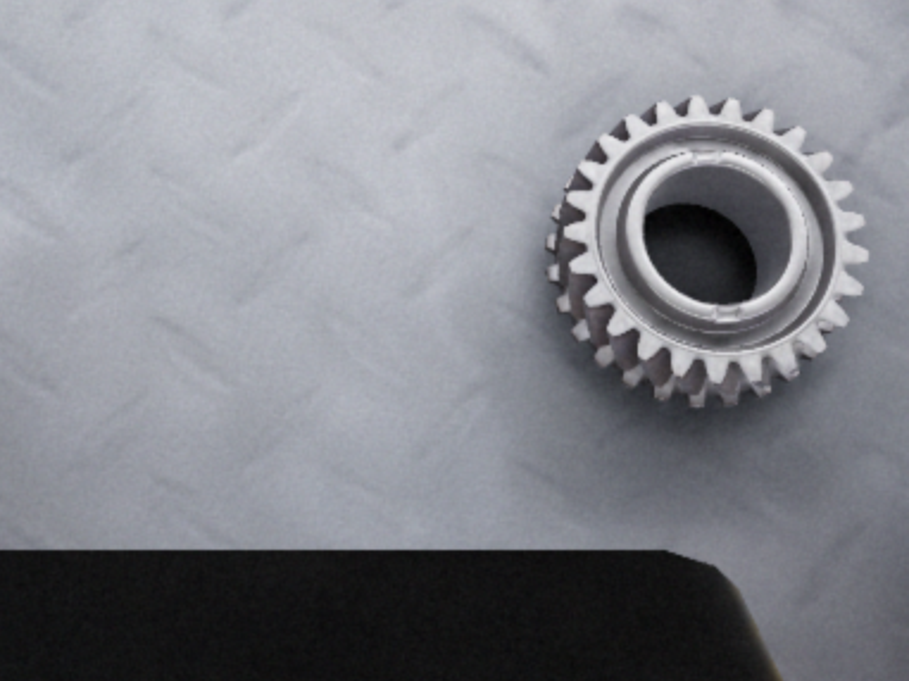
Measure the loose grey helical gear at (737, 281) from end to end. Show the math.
Real size ≈ 6.6 cm
Edges: (591, 148), (818, 354)
Size in the image = √((818 - 591)² + (354 - 148)²) = 307 px
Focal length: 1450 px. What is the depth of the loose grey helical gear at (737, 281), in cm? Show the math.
Distance from the camera = focal length · real size / size in the image = 1450 · 6.6 / 307 = 31.2 cm
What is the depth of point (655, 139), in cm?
32.8
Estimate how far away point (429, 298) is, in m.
0.34
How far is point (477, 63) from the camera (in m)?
0.36
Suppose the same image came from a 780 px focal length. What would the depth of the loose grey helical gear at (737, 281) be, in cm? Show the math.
Distance from the camera = focal length · real size / size in the image = 780 · 6.6 / 307 = 16.8 cm
